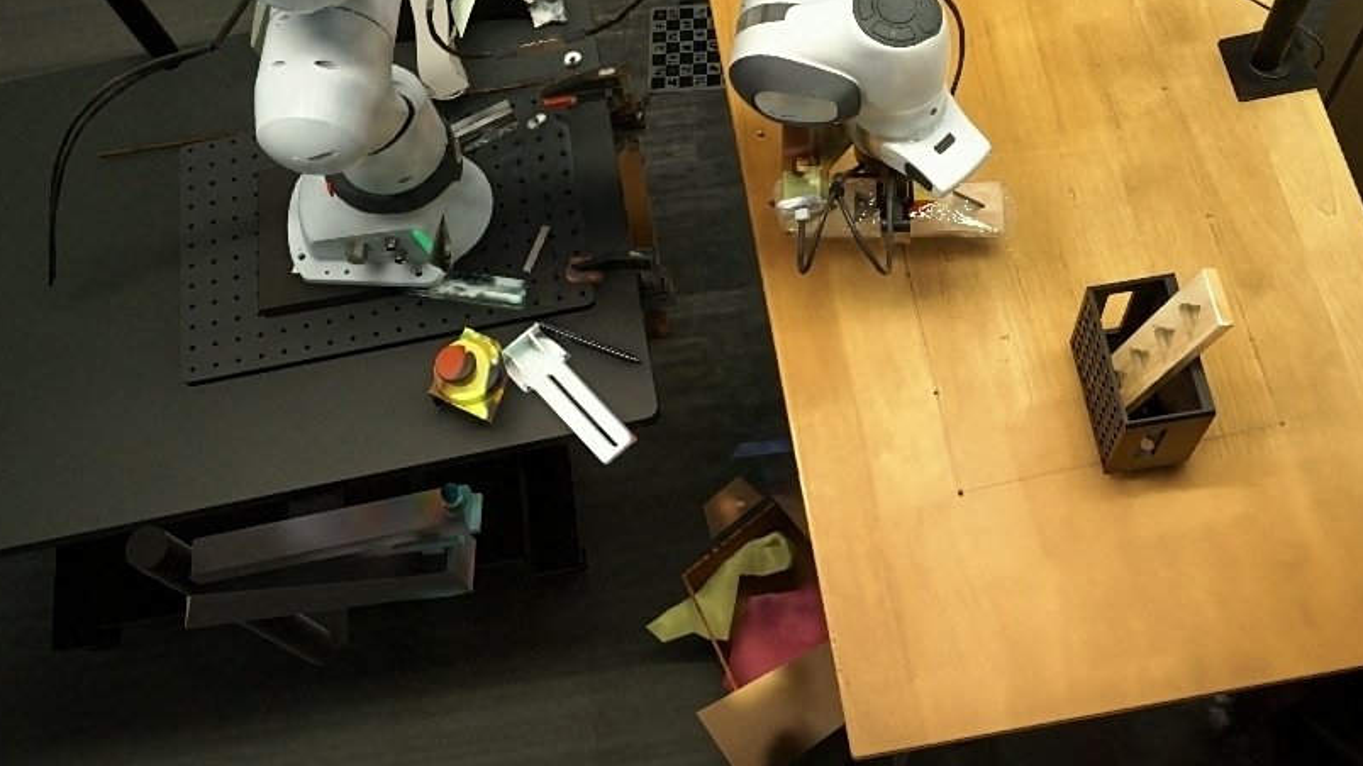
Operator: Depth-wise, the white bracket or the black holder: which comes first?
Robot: the black holder
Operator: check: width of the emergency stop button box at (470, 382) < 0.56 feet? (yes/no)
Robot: yes
